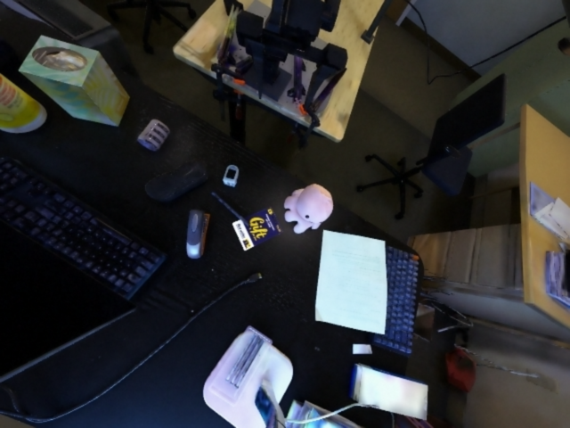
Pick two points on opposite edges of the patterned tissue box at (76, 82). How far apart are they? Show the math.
Physical size: about 17.4 cm
Endpoints: (58, 105), (101, 54)
Size in the image = sqrt((101 - 58)^2 + (105 - 54)^2) = 67 px
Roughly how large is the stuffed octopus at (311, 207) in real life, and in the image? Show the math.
Physical size: about 15.6 cm
Endpoints: (285, 217), (332, 200)
Size in the image = sqrt((332 - 285)^2 + (217 - 200)^2) = 50 px
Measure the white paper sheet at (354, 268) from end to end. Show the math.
Physical size: about 28.4 cm
Endpoints: (349, 327), (358, 235)
Size in the image = sqrt((358 - 349)^2 + (327 - 235)^2) = 92 px
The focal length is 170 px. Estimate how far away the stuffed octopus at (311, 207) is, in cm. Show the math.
Depth = focal length * physical size / size in the image = 170 * 15.6 / 50 = 53.0 cm
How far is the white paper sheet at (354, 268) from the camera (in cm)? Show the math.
Depth = focal length * physical size / size in the image = 170 * 28.4 / 92 = 52.5 cm
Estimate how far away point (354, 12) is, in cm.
91.6
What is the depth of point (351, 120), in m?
1.77
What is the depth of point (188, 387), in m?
0.40
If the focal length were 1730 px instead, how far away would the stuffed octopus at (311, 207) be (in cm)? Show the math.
Depth = focal length * physical size / size in the image = 1730 * 15.6 / 50 = 539.8 cm
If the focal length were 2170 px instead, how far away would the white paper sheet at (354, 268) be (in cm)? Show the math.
Depth = focal length * physical size / size in the image = 2170 * 28.4 / 92 = 669.9 cm
